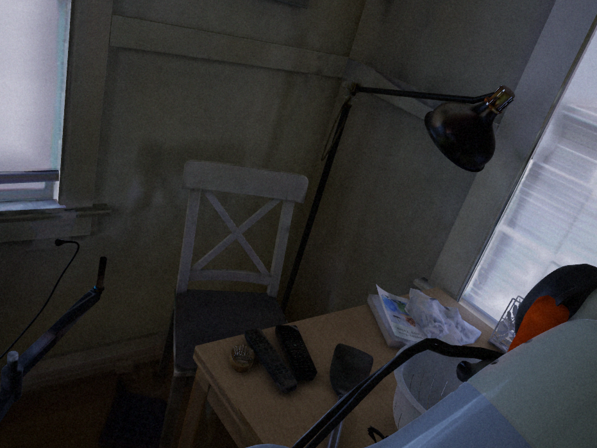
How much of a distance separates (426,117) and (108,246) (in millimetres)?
1163

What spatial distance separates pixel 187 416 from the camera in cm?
120.3

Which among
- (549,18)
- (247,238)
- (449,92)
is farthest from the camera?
(247,238)

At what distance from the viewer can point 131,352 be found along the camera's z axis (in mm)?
2090

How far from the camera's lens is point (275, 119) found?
6.436 ft

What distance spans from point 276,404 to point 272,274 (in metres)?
0.845

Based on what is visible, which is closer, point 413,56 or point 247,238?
point 413,56

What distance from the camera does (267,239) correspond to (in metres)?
2.274

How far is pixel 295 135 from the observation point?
2.063 m

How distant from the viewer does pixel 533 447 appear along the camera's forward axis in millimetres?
312

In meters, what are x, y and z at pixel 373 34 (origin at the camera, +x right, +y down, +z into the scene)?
(0.281, -0.709, 1.921)

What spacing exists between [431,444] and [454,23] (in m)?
1.582

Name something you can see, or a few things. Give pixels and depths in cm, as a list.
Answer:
- white chair (203, 310): 169.9 cm
- black remote (292, 355): 114.4 cm
- black lamp (468, 131): 127.6 cm
- white crumpled paper (429, 310): 142.3 cm

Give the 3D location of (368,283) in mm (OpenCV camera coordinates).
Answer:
(276, 235, 2015)

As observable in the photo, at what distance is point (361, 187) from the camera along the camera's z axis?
201.6 cm

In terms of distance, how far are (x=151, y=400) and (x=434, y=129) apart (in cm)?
139.7

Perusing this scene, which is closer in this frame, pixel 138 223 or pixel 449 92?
pixel 449 92

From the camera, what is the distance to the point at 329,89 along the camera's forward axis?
6.729ft
